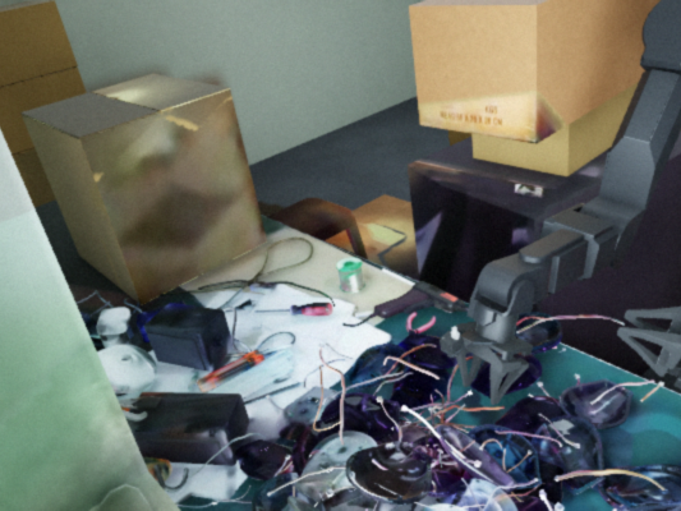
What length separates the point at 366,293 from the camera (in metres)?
1.327

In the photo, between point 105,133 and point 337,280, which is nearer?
point 105,133

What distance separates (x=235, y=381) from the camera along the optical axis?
112.3 centimetres

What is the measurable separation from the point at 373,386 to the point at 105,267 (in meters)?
0.813

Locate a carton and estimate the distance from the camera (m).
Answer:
(153,137), 1.331 m

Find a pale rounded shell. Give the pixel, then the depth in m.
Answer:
[326,451], 0.829 m

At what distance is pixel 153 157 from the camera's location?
4.408 ft

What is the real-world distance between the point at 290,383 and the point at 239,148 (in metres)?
0.620

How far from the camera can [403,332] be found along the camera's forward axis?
1.190m

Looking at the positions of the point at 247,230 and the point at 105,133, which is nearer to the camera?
the point at 105,133

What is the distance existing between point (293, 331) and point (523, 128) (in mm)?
609

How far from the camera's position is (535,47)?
1142 mm

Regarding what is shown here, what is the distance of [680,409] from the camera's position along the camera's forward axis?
3.023 ft

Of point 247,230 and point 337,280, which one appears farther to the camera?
point 247,230

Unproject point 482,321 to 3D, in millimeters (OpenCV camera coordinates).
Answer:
(208, 96, 913)

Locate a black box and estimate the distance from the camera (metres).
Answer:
(180, 331), 1.149 metres

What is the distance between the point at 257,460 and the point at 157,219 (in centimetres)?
67.2

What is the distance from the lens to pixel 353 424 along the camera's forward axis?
88.9 centimetres

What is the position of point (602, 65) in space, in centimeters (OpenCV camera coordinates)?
(56.1, -40.6, 132.9)

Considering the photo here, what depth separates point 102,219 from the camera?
135.6 centimetres

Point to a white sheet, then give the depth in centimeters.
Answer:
[344,309], 127.3 centimeters
